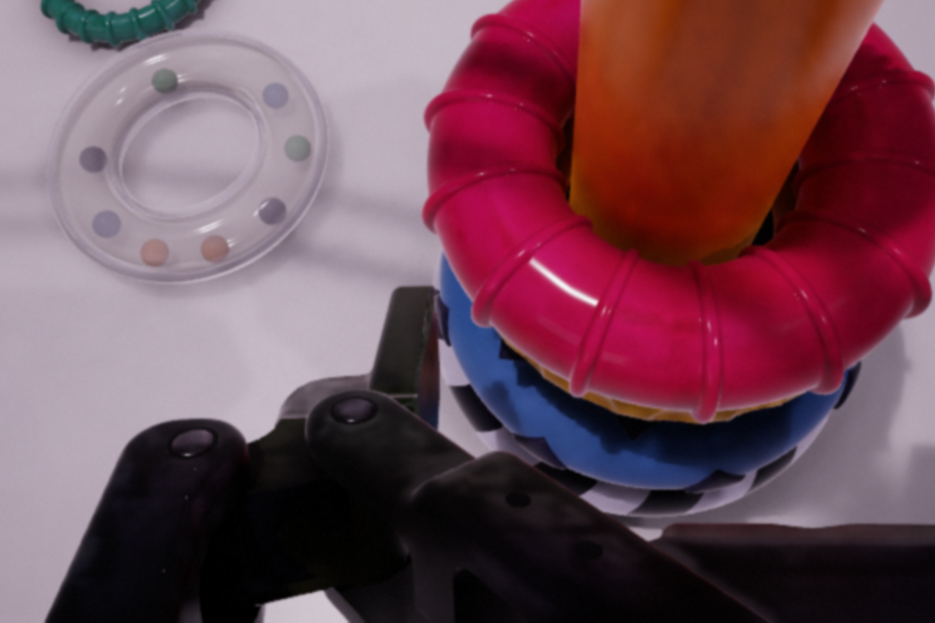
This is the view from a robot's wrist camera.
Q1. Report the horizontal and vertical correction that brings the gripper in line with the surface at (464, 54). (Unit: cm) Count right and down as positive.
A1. [-3.9, -4.0]

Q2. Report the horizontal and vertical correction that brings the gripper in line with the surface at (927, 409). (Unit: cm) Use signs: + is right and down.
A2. [+7.8, +5.5]

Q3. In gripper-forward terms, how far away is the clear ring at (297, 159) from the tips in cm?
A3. 9.2

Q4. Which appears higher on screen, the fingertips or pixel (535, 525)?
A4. the fingertips

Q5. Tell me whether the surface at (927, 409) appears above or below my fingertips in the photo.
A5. below

